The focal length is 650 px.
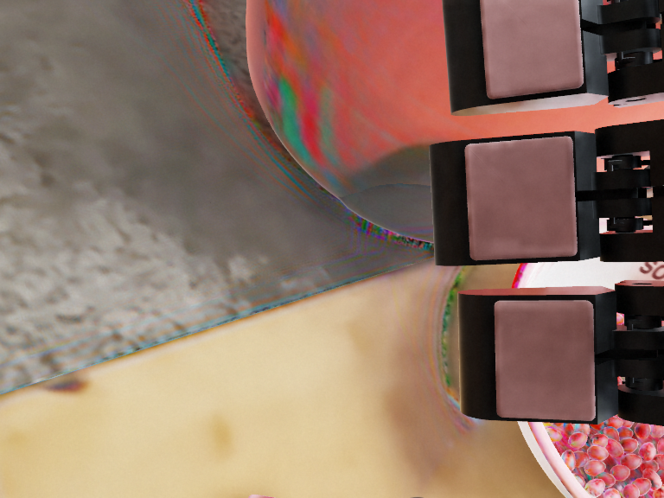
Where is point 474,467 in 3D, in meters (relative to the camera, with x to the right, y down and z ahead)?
(0.071, 0.109, 0.325)

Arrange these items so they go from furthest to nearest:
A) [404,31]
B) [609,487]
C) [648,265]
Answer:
1. [648,265]
2. [609,487]
3. [404,31]

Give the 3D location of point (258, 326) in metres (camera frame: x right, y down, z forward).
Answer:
(-0.037, 0.038, 0.321)

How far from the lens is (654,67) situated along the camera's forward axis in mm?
125

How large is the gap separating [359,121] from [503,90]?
0.176 metres

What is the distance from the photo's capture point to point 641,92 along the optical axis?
127 mm

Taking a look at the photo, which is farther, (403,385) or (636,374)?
(403,385)

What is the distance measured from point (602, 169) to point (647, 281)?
17.1 cm

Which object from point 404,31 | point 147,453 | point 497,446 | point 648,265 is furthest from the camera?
point 648,265

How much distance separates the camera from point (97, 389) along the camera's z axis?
0.928 ft

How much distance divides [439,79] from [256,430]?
174 millimetres

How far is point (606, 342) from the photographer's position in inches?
5.18

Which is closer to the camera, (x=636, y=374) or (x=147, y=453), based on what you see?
(x=636, y=374)

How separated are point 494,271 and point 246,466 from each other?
18.7 cm

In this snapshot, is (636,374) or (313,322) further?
(313,322)

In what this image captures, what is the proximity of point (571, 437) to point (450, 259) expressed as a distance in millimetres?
220

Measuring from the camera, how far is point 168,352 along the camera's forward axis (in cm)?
30.1

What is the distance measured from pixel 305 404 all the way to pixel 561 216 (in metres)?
0.209

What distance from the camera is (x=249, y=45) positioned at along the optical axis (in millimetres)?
361

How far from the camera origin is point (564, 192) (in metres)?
0.127

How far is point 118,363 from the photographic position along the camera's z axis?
29.1 cm

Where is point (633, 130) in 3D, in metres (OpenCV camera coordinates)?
(0.061, -0.024, 0.130)

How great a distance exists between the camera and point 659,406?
0.130 metres
